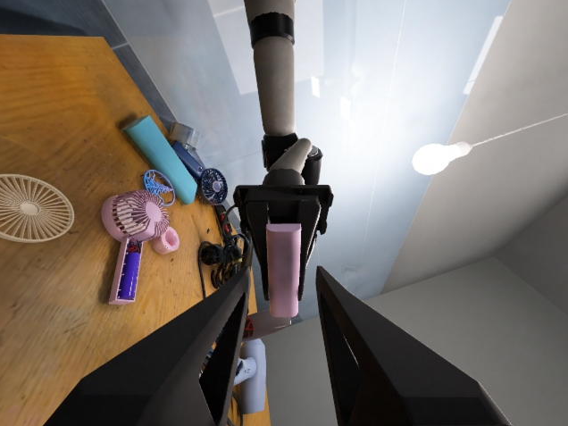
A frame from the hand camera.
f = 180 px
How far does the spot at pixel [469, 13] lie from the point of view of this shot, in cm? 45.8 cm from the camera.
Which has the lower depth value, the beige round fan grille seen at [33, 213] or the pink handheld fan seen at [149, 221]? It looks like the beige round fan grille is nearer.
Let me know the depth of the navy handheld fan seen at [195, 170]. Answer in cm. Somewhere near 45.1 cm.
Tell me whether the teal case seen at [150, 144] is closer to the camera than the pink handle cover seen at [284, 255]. No
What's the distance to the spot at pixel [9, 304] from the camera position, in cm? Estimated at 13.0 cm.
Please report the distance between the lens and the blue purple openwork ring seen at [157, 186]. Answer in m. The blue purple openwork ring seen at [157, 186] sits about 0.321 m away.
